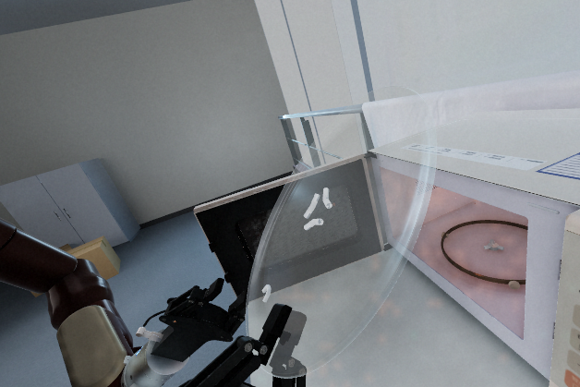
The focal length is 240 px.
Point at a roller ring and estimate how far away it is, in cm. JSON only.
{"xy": [514, 284], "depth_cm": 36.6}
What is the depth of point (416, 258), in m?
0.480
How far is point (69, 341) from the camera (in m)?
0.358
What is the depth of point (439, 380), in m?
0.322
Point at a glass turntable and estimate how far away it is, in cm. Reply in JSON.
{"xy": [383, 137], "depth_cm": 17.7}
